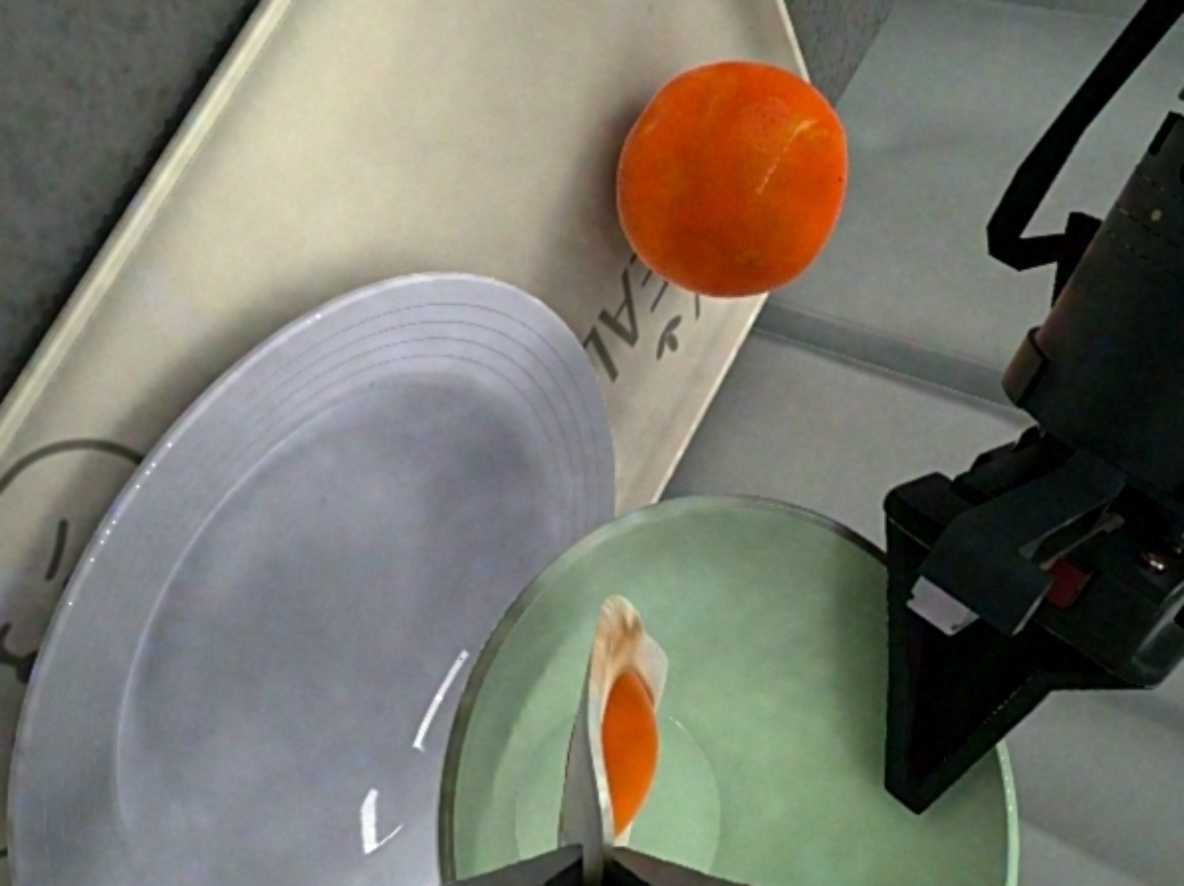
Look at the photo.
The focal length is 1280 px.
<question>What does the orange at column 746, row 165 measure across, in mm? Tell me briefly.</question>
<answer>The span of the orange at column 746, row 165 from edge to edge is 74mm.</answer>
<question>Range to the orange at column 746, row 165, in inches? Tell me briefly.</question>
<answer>The orange at column 746, row 165 has a depth from the camera of 15.3in.</answer>
